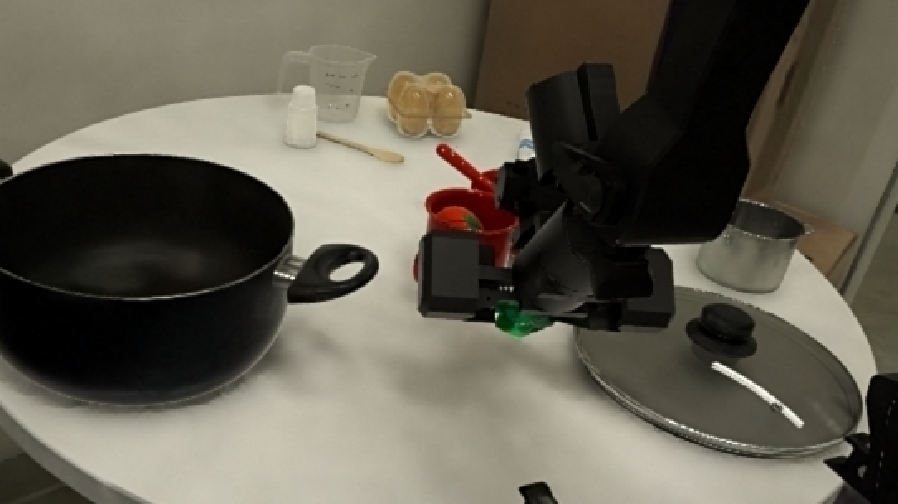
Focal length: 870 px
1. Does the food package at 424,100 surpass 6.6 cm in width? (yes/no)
Yes
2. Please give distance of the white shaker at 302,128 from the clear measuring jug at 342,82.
11.1 cm
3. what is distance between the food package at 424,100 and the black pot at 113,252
51.2 cm
